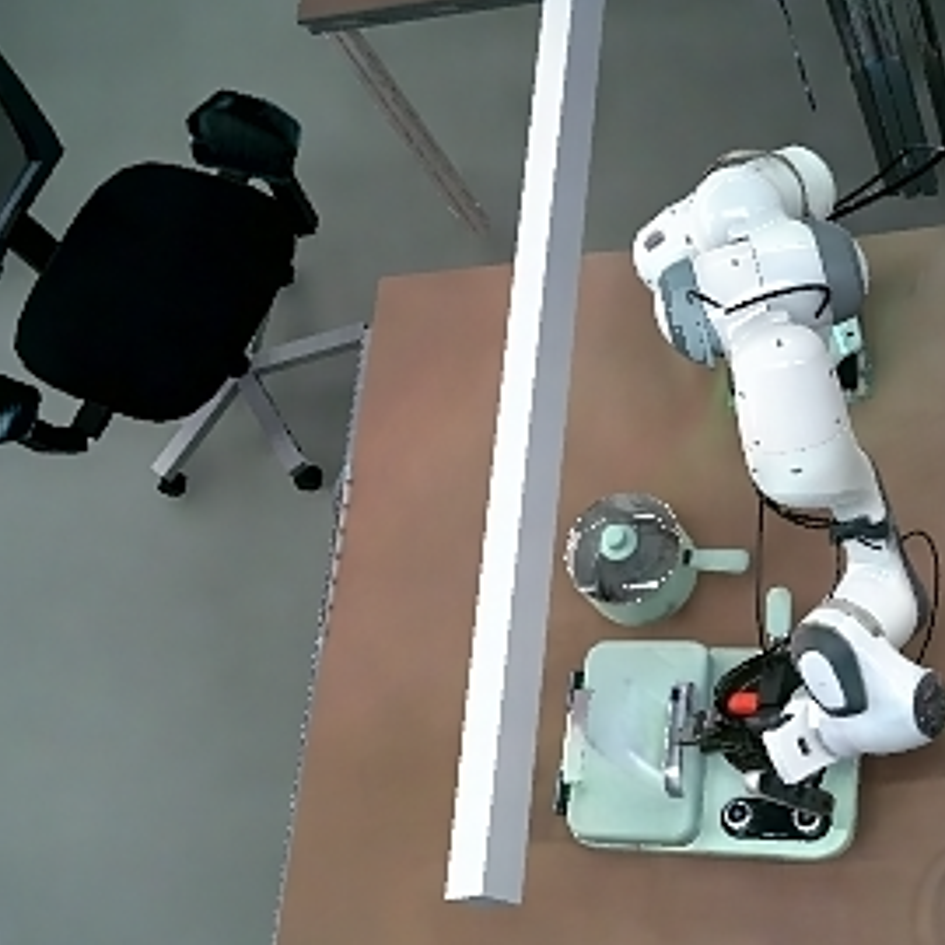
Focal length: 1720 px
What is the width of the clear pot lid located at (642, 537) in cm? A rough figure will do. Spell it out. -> Fifteen centimetres
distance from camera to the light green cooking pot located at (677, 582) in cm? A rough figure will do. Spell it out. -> Two hundred twenty-five centimetres
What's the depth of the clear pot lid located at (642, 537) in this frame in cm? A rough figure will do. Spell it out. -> Two hundred twenty-three centimetres
